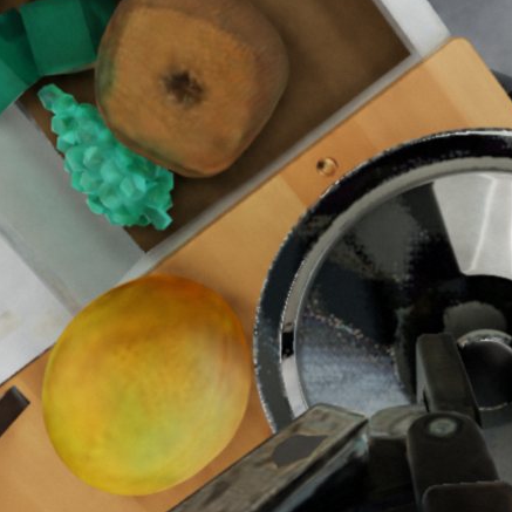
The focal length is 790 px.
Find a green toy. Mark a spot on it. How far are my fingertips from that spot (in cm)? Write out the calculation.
Where the fingertips would meet: pixel (484, 370), depth ~ 16.9 cm
Green toy: pixel (138, 183), depth ~ 32.4 cm
Ahead = object depth - fingertip depth = 32.4 - 16.9 = 15.5 cm
Right of the fingertips ~ -11.6 cm
Down from the fingertips ~ -5.0 cm
Total distance = sqrt(ahead**2 + right**2 + down**2) = sqrt(15.5**2 + (-11.6)**2 + (-5.0)**2) = 20.0 cm
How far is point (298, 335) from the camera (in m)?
0.17
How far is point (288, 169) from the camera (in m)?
0.26
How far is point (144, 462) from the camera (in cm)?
22.7
